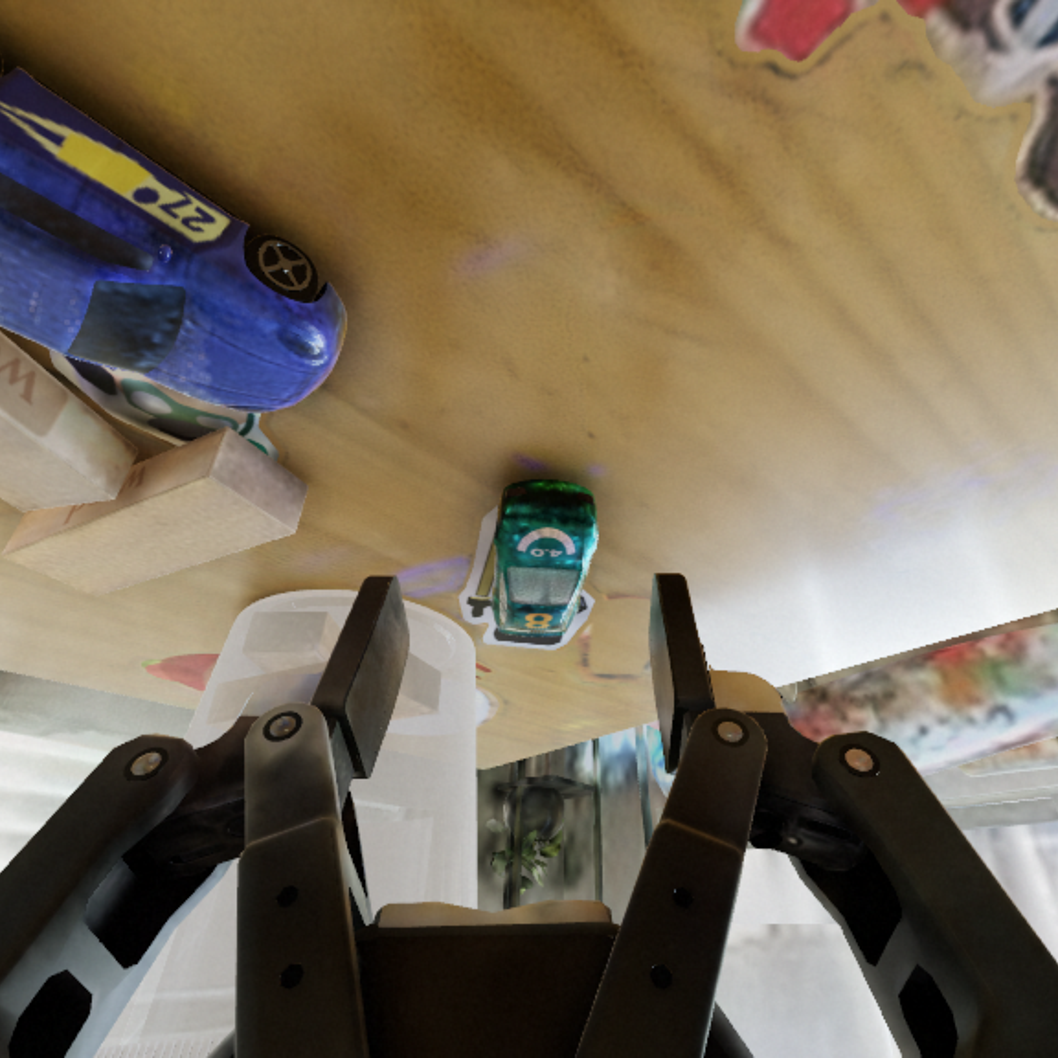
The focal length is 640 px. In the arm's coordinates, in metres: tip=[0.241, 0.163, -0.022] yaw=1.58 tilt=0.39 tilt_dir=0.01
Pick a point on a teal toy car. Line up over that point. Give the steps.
Teal toy car: pixel (542, 557)
Where the gripper would land: (532, 540)
Offset right in the image ≈ 0.003 m
Offset up in the image ≈ -0.007 m
Image right, in the arm's axes = (cos(yaw), sin(yaw)) = (cos(1.58), sin(1.58)) = (-0.009, 1.000)
Image up, in the arm's axes = (-sin(yaw), cos(yaw)) = (-1.000, -0.009)
Move = offset right × image right + offset up × image up = 0.003 × (-0.009, 1.000) + (-0.007) × (-1.000, -0.009) = (0.007, 0.003) m
New position = tip + move = (0.241, 0.163) + (0.007, 0.003) = (0.248, 0.166) m
Distance to move = √(0.007² + 0.003²) = 0.008 m
Already lined up (within 0.02 m)? 0.008 < 0.02, so yes
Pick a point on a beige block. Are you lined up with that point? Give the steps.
Beige block: pixel (212, 507)
Where the gripper would land: (532, 540)
Offset right in the image ≈ -0.071 m
Offset up in the image ≈ 0.016 m
Image right, in the arm's axes = (cos(yaw), sin(yaw)) = (cos(1.58), sin(1.58)) = (-0.009, 1.000)
Image up, in the arm's axes = (-sin(yaw), cos(yaw)) = (-1.000, -0.009)
Move = offset right × image right + offset up × image up = -0.071 × (-0.009, 1.000) + 0.016 × (-1.000, -0.009) = (-0.015, -0.071) m
New position = tip + move = (0.241, 0.163) + (-0.015, -0.071) = (0.226, 0.092) m
Distance to move = √((-0.015)² + (-0.071)²) = 0.073 m
Lined up (within 0.02 m)? 0.073 ≥ 0.02, so no
